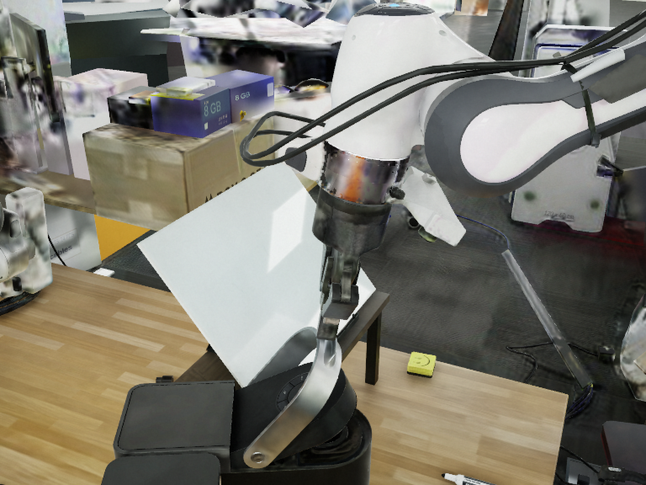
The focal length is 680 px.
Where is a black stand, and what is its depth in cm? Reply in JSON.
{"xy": [351, 339], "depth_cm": 112.9}
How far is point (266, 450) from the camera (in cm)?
75.4
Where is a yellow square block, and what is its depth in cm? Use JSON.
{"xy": [427, 363], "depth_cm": 136.3}
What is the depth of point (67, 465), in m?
1.141
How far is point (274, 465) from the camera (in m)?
0.776
